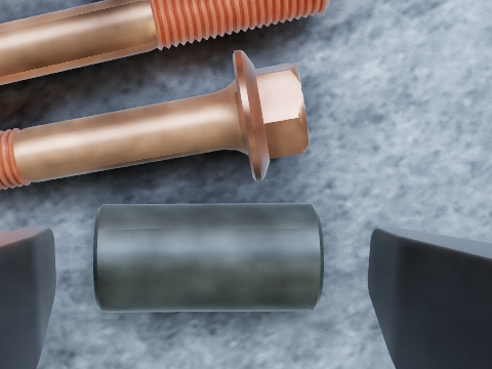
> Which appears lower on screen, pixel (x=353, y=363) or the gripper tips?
Pixel (x=353, y=363)
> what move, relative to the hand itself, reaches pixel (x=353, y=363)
Right by 1.1 inches, down by 1.0 inches and forward by 0.6 inches
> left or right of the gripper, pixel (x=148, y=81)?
Left
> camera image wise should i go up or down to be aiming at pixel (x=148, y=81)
Up
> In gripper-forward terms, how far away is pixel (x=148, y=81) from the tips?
About 0.6 inches
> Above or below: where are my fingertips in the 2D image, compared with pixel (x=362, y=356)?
Above
